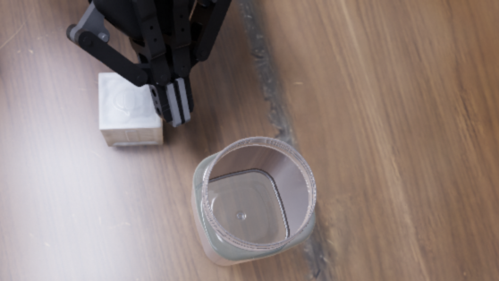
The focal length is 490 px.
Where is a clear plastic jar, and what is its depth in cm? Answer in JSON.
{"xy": [230, 206], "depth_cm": 46.8}
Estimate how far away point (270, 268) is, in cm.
46.3
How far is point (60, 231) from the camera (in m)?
0.465
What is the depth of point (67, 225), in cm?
46.6
